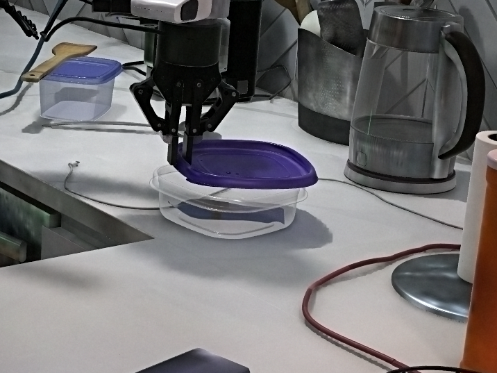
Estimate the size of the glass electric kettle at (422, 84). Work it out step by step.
Actual span ≈ 23.3 cm
Opposite edges: (405, 176), (437, 9)
Span in the image = sqrt((437 - 405)^2 + (176 - 9)^2) = 170 px
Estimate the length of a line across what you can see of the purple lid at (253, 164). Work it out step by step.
Actual span ≈ 16.8 cm
Opposite edges: (177, 162), (312, 166)
Span in the image = sqrt((312 - 177)^2 + (166 - 162)^2) = 135 px
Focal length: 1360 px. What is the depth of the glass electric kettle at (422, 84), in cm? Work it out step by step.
Distance = focal length * actual span / span in the image = 1360 * 23.3 / 170 = 186.4 cm
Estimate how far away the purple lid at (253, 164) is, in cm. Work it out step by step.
Distance = focal length * actual span / span in the image = 1360 * 16.8 / 135 = 169.2 cm
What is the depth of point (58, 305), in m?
1.369
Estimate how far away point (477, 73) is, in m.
1.769
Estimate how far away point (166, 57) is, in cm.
156.7
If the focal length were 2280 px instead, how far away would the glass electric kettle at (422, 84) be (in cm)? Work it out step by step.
Distance = focal length * actual span / span in the image = 2280 * 23.3 / 170 = 312.5 cm
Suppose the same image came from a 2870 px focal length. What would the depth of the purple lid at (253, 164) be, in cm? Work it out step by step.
Distance = focal length * actual span / span in the image = 2870 * 16.8 / 135 = 357.2 cm
